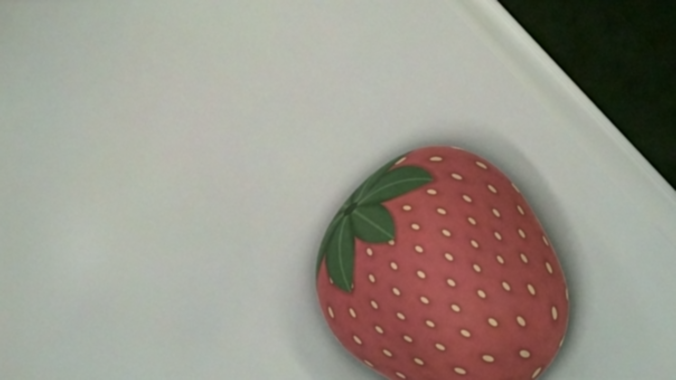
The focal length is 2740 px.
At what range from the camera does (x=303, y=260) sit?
645mm

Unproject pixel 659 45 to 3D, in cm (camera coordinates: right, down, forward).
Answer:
(14.5, -6.5, 123.4)

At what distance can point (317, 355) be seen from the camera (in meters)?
0.640

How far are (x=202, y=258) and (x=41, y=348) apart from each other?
1.74 inches

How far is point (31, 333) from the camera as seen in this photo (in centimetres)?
65.5

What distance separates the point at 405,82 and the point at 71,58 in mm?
83

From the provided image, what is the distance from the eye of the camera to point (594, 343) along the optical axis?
62.8cm

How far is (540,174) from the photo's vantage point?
63.8 centimetres

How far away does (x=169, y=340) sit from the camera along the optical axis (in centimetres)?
64.8

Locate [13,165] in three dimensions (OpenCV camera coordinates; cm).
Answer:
(-7.9, -0.6, 66.4)

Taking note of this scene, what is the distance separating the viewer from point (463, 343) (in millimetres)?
601

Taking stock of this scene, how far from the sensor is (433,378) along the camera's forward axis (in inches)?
23.97

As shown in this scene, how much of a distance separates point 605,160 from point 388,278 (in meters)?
0.066

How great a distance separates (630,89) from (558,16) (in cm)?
4.8

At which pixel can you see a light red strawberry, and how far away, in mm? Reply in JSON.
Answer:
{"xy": [406, 294], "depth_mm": 600}
